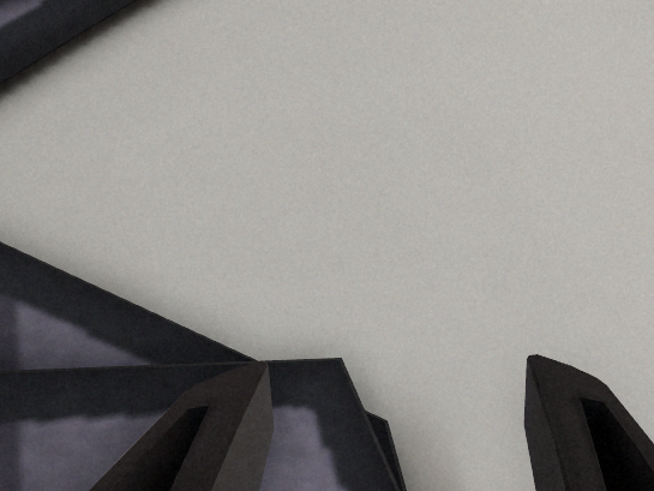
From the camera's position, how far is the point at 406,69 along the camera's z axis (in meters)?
0.164

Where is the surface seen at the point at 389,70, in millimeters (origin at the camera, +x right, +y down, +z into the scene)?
(14, -37, 163)

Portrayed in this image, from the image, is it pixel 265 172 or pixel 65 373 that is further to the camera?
pixel 265 172

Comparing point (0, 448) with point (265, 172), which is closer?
point (0, 448)

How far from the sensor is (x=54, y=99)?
145 millimetres

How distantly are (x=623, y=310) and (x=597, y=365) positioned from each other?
0.046ft

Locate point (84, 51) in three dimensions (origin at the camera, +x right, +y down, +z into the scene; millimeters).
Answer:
(-45, -37, 152)

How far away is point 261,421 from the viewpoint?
0.084 m

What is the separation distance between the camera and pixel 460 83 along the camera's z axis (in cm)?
16.5

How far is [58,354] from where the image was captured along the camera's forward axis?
11.4cm

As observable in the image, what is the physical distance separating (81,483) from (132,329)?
0.024 meters

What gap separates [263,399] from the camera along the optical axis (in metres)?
0.085

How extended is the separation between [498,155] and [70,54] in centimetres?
8.5

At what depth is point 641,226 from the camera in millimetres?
152

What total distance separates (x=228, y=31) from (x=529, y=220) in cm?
7.2

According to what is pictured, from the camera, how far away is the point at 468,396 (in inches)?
4.96

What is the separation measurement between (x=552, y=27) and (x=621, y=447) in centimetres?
13.5

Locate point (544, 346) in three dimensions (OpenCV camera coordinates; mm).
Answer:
(39, 18, 133)

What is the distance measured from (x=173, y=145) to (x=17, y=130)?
26mm

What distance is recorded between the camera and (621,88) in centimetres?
17.3
